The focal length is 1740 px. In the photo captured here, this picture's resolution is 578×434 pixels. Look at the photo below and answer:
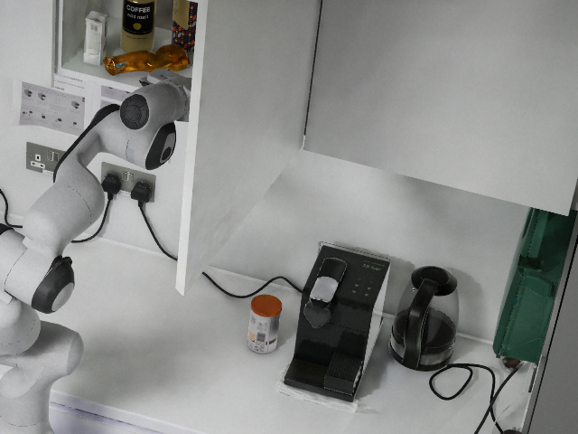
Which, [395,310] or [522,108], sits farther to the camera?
[395,310]

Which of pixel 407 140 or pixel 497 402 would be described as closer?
pixel 407 140

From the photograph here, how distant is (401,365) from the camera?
14.041 ft

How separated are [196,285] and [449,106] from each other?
104.1cm

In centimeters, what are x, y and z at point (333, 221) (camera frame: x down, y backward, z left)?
(1.2, -430.7, -11.1)

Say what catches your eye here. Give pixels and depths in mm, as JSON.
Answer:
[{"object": "black coffee machine", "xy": [333, 369], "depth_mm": 4130}, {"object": "small white box", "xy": [92, 30], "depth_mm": 3913}, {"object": "open overhead cabinet door", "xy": [240, 63], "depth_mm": 3286}, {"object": "green container", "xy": [517, 334], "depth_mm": 3832}, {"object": "kettle jug", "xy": [412, 330], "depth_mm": 4127}, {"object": "electrical fitting", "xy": [127, 174], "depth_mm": 4405}]

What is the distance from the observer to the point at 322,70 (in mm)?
3719

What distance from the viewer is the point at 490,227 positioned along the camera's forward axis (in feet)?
13.722

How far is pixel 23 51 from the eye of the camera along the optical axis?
3.913 metres

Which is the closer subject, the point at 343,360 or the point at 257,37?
the point at 257,37

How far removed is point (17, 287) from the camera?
3378mm

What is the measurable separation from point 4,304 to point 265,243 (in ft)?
3.653

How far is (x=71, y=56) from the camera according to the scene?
3985 millimetres

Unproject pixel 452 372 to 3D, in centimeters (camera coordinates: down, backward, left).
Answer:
(38.3, -427.7, -40.1)

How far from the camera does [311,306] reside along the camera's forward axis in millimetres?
4067

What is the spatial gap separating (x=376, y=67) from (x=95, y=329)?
1.067 metres

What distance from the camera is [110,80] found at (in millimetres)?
3923

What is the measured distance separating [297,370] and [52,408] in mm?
590
